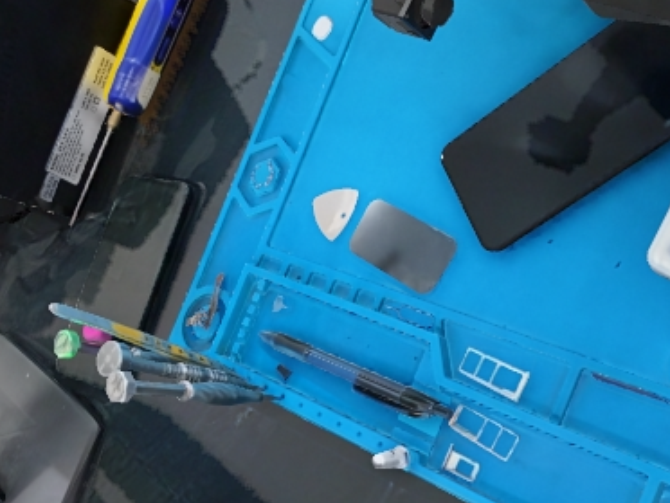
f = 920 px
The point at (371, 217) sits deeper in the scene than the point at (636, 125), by 8.7 cm.
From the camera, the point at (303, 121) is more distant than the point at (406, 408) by 12.6 cm.
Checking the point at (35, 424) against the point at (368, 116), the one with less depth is the point at (368, 116).
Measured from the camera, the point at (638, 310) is 43.2 cm away.
